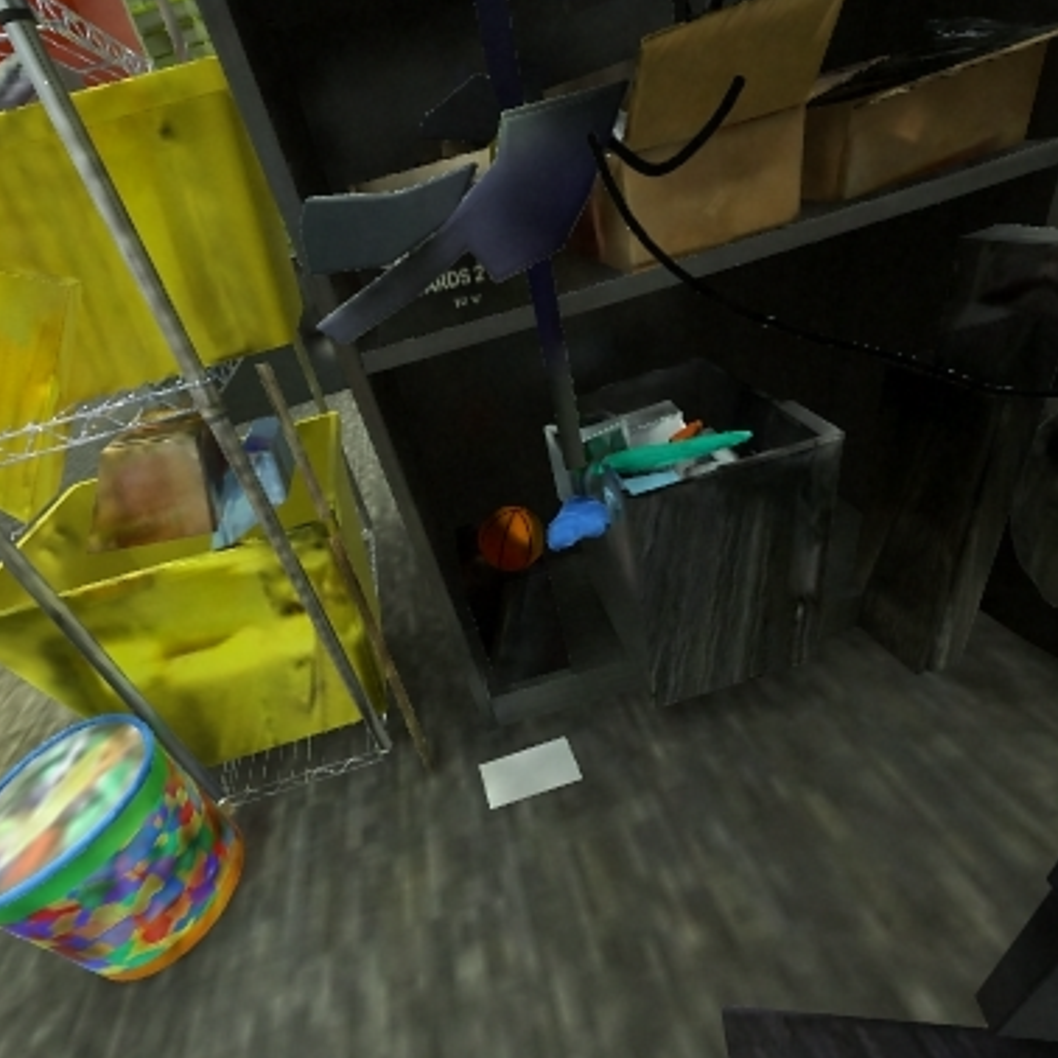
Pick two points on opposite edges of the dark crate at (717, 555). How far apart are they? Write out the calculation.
Real span ~ 56.6 cm
Edges: (661, 369), (754, 677)
Apparent span = sqrt((754 - 661)**2 + (677 - 369)**2) = 322 px
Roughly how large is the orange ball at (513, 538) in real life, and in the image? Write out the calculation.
Real span ~ 10.7 cm
Edges: (479, 538), (545, 538)
Apparent span = 545 - 479 = 66 px
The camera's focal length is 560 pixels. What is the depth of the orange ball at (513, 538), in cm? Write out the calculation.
Depth = focal length * real span / apparent span = 560 * 10.7 / 66 = 90.8 cm
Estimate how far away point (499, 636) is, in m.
0.978
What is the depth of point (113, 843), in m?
0.784
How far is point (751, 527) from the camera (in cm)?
75.5
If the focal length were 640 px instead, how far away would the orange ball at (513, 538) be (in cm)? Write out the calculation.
Depth = focal length * real span / apparent span = 640 * 10.7 / 66 = 103.8 cm
